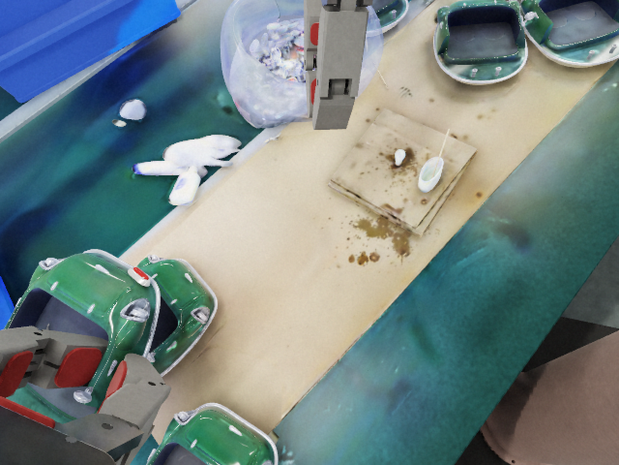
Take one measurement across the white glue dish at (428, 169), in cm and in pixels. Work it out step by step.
True size ≈ 5.0 cm
Opposite edges: (425, 192), (434, 157)
Apparent size = √((434 - 425)² + (192 - 157)²) = 36 px
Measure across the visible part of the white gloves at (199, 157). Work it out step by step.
True size ≈ 10.9 cm
Opposite edges: (174, 163), (239, 149)
Apparent size = √((239 - 174)² + (163 - 149)²) = 66 px
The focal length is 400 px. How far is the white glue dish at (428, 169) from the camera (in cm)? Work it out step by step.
Distance from the camera = focal length × true size / apparent size = 400 × 5.0 / 36 = 55.6 cm
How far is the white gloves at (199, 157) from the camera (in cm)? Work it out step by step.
Distance from the camera = focal length × true size / apparent size = 400 × 10.9 / 66 = 66.1 cm
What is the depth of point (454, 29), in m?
0.665
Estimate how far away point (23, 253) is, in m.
0.636
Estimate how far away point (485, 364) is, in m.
0.457
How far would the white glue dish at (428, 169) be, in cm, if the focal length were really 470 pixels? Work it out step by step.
Distance from the camera = focal length × true size / apparent size = 470 × 5.0 / 36 = 65.3 cm
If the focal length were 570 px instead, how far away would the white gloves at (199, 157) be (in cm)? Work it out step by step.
Distance from the camera = focal length × true size / apparent size = 570 × 10.9 / 66 = 94.1 cm
